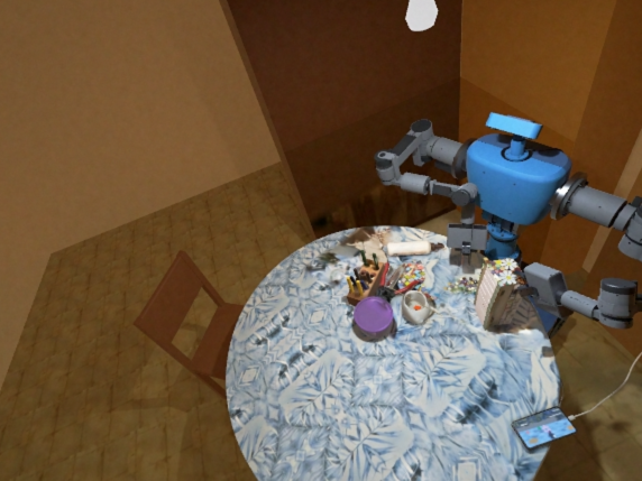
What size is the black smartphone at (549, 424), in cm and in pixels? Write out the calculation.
Physical span ≈ 15.3 cm
Endpoints: (518, 436), (568, 418)
Span in pixels = sqrt((568 - 518)^2 + (436 - 418)^2) = 53 px
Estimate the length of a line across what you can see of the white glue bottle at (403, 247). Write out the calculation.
Physical span ≈ 18.3 cm
Endpoints: (387, 249), (430, 246)
Span in pixels = sqrt((430 - 387)^2 + (249 - 246)^2) = 43 px
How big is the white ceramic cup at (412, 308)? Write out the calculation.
Physical span ≈ 10.8 cm
Endpoints: (405, 316), (425, 296)
Span in pixels = sqrt((425 - 405)^2 + (316 - 296)^2) = 28 px
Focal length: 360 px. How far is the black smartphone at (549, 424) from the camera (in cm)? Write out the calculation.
Distance = focal length * physical span / span in pixels = 360 * 15.3 / 53 = 103.9 cm
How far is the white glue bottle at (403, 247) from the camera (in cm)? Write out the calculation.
Distance = focal length * physical span / span in pixels = 360 * 18.3 / 43 = 153.2 cm
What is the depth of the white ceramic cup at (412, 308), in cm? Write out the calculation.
Distance = focal length * physical span / span in pixels = 360 * 10.8 / 28 = 138.9 cm
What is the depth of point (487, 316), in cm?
123.3
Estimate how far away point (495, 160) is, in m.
1.21
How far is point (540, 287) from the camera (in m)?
1.00
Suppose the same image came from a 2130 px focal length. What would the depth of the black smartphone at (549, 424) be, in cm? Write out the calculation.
Distance = focal length * physical span / span in pixels = 2130 * 15.3 / 53 = 614.9 cm
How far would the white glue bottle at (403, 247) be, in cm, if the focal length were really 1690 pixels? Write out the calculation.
Distance = focal length * physical span / span in pixels = 1690 * 18.3 / 43 = 719.2 cm
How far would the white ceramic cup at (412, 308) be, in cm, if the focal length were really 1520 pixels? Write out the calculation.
Distance = focal length * physical span / span in pixels = 1520 * 10.8 / 28 = 586.3 cm
